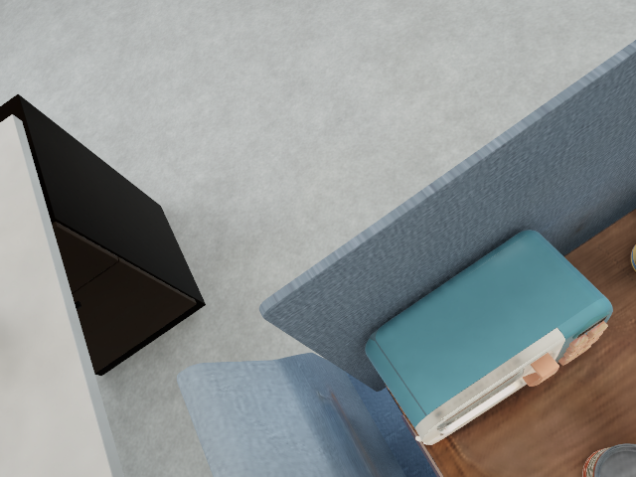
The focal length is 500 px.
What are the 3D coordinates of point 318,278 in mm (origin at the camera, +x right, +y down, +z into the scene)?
(0, 30, 382)

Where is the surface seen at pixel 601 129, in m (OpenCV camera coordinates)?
(0.248, -0.095, 0.441)

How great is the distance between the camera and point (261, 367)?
0.61m

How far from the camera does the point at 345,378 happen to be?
86.6 centimetres

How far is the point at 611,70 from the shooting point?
370 millimetres

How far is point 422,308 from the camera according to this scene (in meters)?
0.50

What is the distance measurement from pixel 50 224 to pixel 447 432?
823 mm

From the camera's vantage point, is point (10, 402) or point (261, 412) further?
point (10, 402)

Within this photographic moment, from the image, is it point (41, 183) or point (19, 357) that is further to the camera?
point (41, 183)

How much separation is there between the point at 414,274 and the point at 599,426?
0.917 ft

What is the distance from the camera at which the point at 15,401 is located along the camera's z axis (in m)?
0.81

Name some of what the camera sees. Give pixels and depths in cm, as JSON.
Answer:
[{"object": "teal toy microwave", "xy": [518, 293], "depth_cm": 48.0}]

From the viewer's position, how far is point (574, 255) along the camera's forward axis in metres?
0.62

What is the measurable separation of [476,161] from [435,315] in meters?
0.18

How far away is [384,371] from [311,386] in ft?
0.61

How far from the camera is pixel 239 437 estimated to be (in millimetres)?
556

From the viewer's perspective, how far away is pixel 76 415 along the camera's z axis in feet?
2.50

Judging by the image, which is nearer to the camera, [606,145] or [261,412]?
[606,145]
